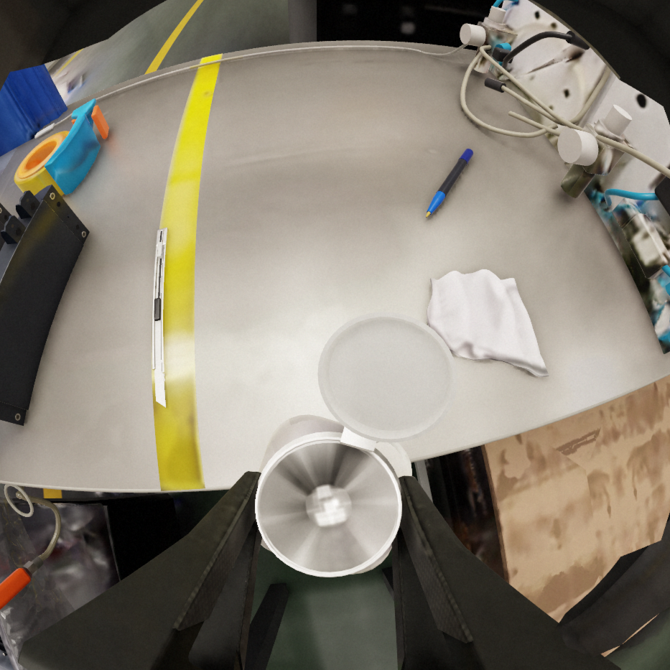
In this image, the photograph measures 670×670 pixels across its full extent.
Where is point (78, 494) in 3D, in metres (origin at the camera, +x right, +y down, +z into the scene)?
(-0.822, 0.507, 0.794)

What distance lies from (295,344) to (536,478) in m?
0.37

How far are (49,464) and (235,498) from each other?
27.5cm

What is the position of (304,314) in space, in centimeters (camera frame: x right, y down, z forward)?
(-2.4, -1.6, 26.7)

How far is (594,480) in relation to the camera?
0.37 meters

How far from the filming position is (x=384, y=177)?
32.7 cm

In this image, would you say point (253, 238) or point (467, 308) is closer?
point (467, 308)

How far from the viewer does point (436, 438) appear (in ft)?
0.77

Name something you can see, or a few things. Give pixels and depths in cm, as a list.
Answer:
- white cloth (465, 319): 25.6 cm

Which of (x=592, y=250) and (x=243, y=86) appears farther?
(x=243, y=86)

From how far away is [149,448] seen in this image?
8.86 inches

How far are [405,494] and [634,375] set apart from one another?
33.1 centimetres

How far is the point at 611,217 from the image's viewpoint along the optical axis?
30.7cm

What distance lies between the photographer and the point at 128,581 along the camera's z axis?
1.62 inches

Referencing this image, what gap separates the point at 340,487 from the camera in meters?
0.08

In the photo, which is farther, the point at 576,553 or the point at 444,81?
the point at 444,81

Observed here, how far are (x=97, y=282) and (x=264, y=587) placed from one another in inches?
33.77

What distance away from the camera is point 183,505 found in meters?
0.81
